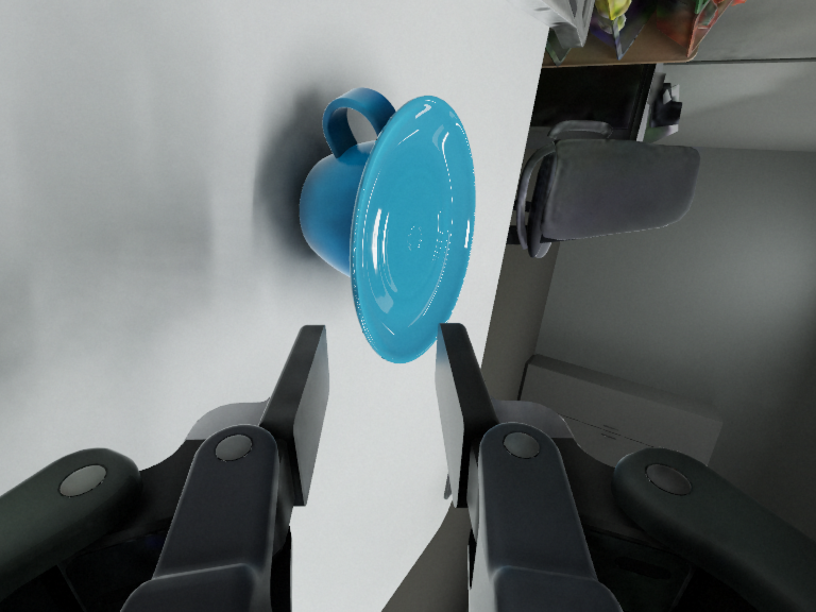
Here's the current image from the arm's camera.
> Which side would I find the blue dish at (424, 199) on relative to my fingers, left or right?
right
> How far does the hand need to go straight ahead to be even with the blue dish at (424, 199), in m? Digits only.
0.074
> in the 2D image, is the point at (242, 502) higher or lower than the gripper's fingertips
lower
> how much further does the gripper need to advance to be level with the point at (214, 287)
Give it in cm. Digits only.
3.8
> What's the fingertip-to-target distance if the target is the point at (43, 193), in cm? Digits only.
8.8
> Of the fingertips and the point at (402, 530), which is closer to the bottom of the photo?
the point at (402, 530)
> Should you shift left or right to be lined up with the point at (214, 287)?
left
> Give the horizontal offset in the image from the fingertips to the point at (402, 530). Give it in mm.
right: 12
